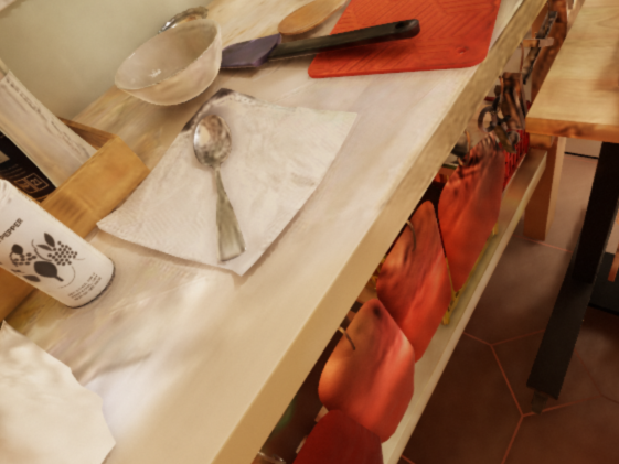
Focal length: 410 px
Is the white bowl seen at <195, 54> at a shallower depth than the white shaker seen at <20, 236>? True or false? False.
Give me the range from the camera to the red oven mitt seen at <473, 185>. 550 millimetres.
Can you tell me whether the white paper seen at <265, 190> or the black handled spatula seen at <247, 49> is closer to the camera? The white paper.
Has the spot at <545, 25> got more than 270 millimetres of space between it and the camera? True or false? True.
Say the depth of the spot at <253, 208>. 352 millimetres.
Please report the distance between the lens and the spot at <280, 166>. 374 millimetres.
Say whether the spot at <371, 440> is located less than 1000 millimetres from the camera that shot this. True or false? True.
